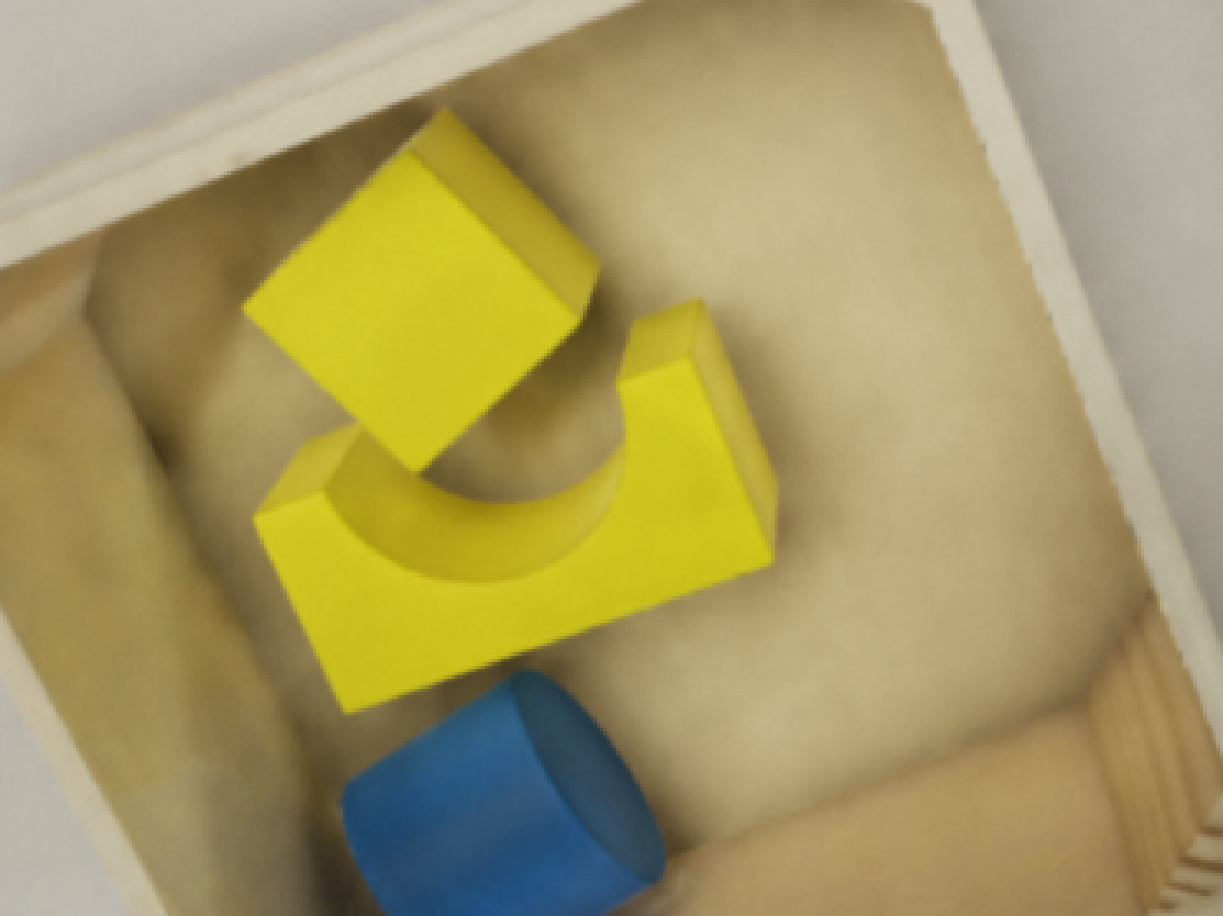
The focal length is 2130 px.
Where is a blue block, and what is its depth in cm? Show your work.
Position in the image: (473, 851)
Opposite edges: (382, 907), (619, 756)
Span in the image = sqrt((619 - 382)^2 + (907 - 756)^2) = 281 px
Actual span: about 3.9 cm
Depth = focal length * actual span / span in the image = 2130 * 3.9 / 281 = 29.6 cm
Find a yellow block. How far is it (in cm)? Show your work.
Position in the image: (393, 594)
Opposite edges: (287, 595), (754, 423)
Span in the image = sqrt((754 - 287)^2 + (595 - 423)^2) = 498 px
Actual span: about 6.4 cm
Depth = focal length * actual span / span in the image = 2130 * 6.4 / 498 = 27.4 cm
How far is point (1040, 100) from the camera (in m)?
0.289
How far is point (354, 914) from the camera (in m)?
0.303
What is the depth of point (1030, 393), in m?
0.296
